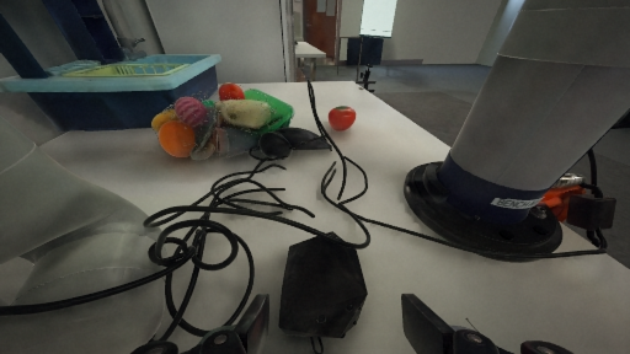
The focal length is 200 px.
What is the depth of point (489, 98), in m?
0.179
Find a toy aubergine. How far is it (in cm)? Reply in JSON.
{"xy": [281, 144], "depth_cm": 31.5}
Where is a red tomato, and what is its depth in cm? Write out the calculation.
Position in the image: (347, 118)
Edges: (328, 118), (355, 118)
Apparent size = 355 - 328 = 27 px
True size ≈ 5.5 cm
Depth = focal length × true size / apparent size = 200 × 5.5 / 27 = 40.7 cm
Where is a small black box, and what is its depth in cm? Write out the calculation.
Position in the image: (327, 285)
Edges: (281, 288), (364, 303)
Apparent size = √((364 - 281)² + (303 - 288)²) = 84 px
True size ≈ 5.6 cm
Depth = focal length × true size / apparent size = 200 × 5.6 / 84 = 13.3 cm
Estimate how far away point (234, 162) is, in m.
0.332
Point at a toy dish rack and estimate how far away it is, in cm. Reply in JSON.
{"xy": [111, 70], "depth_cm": 46.1}
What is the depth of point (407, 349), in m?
0.141
